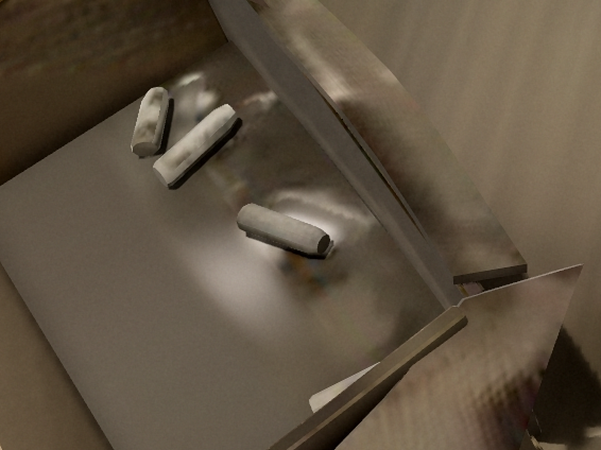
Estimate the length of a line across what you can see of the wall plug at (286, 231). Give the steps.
Physical span ≈ 2.2 cm
Edge pixels: (237, 213), (328, 246)
Apparent span = √((328 - 237)² + (246 - 213)²) = 97 px
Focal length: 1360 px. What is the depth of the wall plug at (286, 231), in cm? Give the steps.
Distance from the camera = focal length · physical span / apparent span = 1360 · 2.2 / 97 = 30.8 cm
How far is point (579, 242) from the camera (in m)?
0.296
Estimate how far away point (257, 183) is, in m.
0.311
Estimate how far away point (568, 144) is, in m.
0.307
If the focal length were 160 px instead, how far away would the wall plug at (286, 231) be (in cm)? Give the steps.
Distance from the camera = focal length · physical span / apparent span = 160 · 2.2 / 97 = 3.6 cm
